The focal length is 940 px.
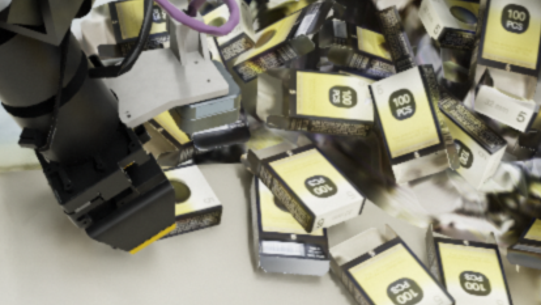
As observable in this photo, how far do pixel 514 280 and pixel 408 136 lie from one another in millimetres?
133

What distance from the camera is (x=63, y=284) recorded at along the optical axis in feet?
2.008

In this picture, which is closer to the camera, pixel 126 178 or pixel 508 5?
pixel 126 178

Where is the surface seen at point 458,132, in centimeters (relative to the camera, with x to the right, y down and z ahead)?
(14.1, -1.5, 70.0)

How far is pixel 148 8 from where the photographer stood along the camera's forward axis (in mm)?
546

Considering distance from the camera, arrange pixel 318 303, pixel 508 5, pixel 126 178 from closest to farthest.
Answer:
pixel 126 178 < pixel 318 303 < pixel 508 5

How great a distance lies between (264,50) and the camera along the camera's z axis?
763 millimetres

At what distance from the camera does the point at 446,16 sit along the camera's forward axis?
2.445 feet

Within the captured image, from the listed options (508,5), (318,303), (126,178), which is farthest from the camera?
(508,5)

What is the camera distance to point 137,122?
22.56 inches

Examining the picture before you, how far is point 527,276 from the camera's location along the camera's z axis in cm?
69.5

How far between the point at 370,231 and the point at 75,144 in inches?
9.31

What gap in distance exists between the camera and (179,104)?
0.575 m

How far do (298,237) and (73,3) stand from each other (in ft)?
0.822

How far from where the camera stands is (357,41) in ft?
2.496

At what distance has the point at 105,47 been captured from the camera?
77.6 centimetres

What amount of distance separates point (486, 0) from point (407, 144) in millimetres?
129

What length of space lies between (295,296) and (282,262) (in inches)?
0.98

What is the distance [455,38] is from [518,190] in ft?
0.426

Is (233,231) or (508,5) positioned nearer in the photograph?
(233,231)

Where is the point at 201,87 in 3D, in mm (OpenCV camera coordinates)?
(-42, -40, 583)

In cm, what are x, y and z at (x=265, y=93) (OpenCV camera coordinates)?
(-0.4, -4.6, 74.1)
